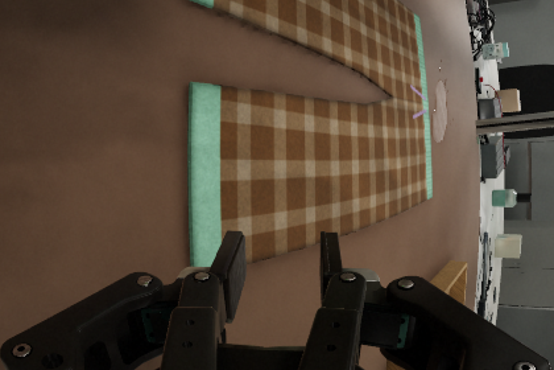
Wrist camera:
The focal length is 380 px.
How far do the arm's fingertips sit from the trousers at <322, 184> in cm? Digits only.
18.3

Estimate the straight-line distance from the gripper tips to the spot at <400, 189>. In cm, please. Digits only.
36.0

